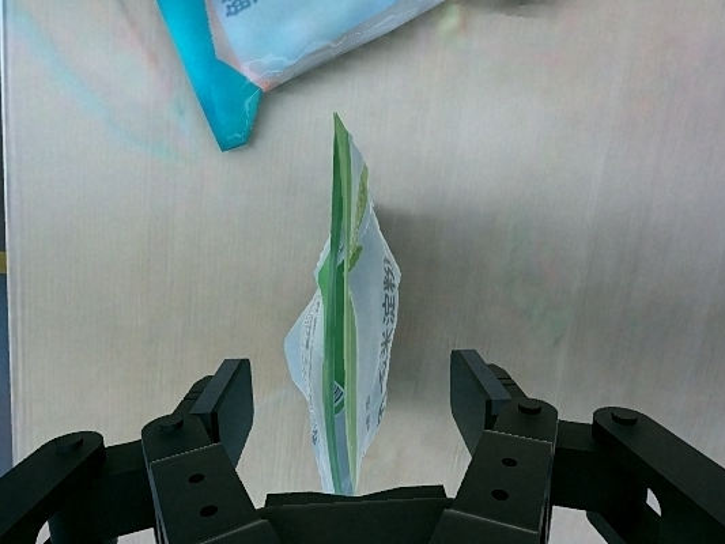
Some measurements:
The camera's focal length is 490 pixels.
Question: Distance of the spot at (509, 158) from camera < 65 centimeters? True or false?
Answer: True

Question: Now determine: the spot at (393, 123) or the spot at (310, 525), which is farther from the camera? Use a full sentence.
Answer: Comparing the spot at (393, 123) with the spot at (310, 525), the object at greater depth is the spot at (393, 123).

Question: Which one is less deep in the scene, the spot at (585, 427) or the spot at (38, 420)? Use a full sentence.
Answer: In this photo, of the spot at (585, 427) and the spot at (38, 420), the one closer to the camera is the spot at (585, 427).

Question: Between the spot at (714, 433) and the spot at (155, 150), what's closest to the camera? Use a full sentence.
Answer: Of the spot at (714, 433) and the spot at (155, 150), the lower depth value goes to the spot at (155, 150).

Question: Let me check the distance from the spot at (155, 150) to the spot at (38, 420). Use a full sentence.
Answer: From the spot at (155, 150) to the spot at (38, 420) it is 19.2 centimeters.

